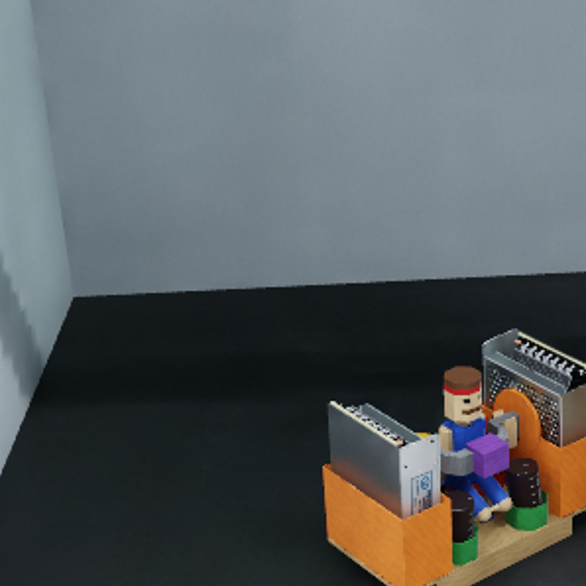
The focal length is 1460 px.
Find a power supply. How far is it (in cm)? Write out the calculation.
Location: (368, 445)
Edge pixels: (365, 494), (397, 422)
Size in pixels = √((397 - 365)² + (494 - 422)²) = 79 px
Physical size ≈ 6.3 cm
Distance from the camera = focal length × physical size / size in pixels = 1460 × 6.3 / 79 = 116.4 cm
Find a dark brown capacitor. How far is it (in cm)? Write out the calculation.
Location: (516, 478)
Edge pixels: (520, 458), (526, 509)
Size in pixels = √((526 - 520)² + (509 - 458)²) = 51 px
Physical size ≈ 4.3 cm
Distance from the camera = focal length × physical size / size in pixels = 1460 × 4.3 / 51 = 123.1 cm
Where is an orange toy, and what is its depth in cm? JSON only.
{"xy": [356, 522], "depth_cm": 119.2}
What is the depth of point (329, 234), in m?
1.756
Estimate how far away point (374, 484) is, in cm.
116.1
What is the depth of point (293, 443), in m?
1.434
